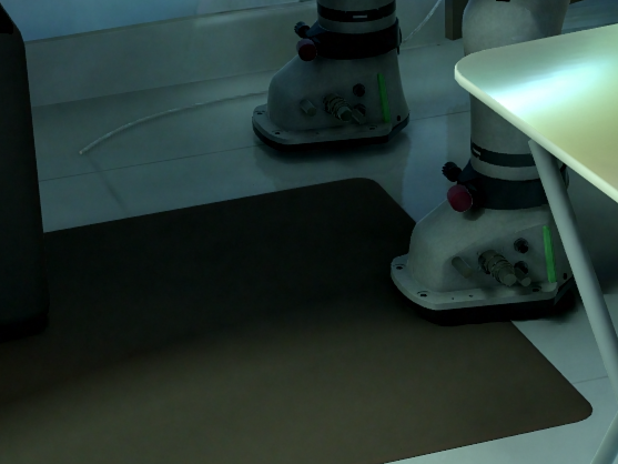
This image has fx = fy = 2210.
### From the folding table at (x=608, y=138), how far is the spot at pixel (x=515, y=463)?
The real-world distance between the folding table at (x=608, y=138) and the spot at pixel (x=515, y=463) is approximately 0.53 meters.

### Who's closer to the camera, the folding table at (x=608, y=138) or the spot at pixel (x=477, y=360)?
The nearer to the camera, of the folding table at (x=608, y=138) and the spot at pixel (x=477, y=360), is the folding table at (x=608, y=138).

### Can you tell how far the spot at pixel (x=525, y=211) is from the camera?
The range from the camera to the spot at pixel (x=525, y=211) is 2.61 meters.

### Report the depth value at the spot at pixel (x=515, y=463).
Looking through the camera, the spot at pixel (x=515, y=463) is about 2.34 meters away.

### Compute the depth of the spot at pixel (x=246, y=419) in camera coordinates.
The image puts the spot at pixel (x=246, y=419) at a depth of 2.44 meters.

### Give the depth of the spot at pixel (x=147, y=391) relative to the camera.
In camera coordinates, the spot at pixel (x=147, y=391) has a depth of 2.51 meters.

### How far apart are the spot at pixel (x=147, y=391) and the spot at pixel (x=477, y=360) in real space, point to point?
The 3D distance between the spot at pixel (x=147, y=391) and the spot at pixel (x=477, y=360) comes to 0.38 meters.

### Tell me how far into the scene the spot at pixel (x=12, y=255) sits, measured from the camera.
The camera sees the spot at pixel (x=12, y=255) at a depth of 2.58 meters.

